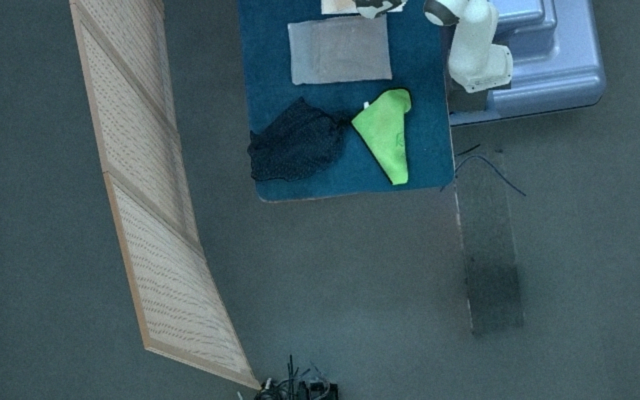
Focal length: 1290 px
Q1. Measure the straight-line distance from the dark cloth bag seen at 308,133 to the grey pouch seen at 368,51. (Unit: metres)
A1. ~0.36 meters

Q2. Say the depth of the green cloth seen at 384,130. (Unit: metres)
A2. ~4.52 meters

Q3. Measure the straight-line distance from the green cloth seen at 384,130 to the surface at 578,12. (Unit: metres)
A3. ~0.99 meters

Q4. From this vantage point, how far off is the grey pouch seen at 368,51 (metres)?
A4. ~4.56 meters

